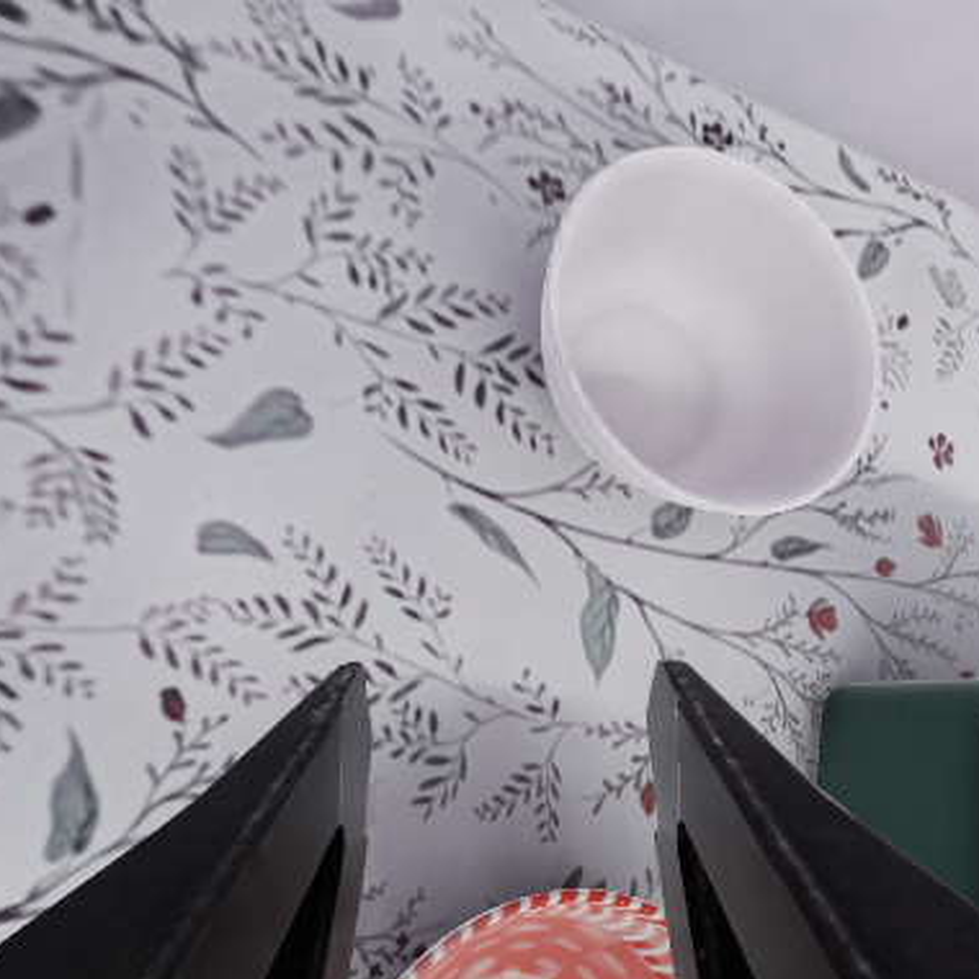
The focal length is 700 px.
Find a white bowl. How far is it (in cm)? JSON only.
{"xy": [704, 289], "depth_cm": 26.5}
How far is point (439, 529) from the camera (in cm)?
23.5
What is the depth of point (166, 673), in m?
0.200
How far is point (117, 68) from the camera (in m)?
0.228
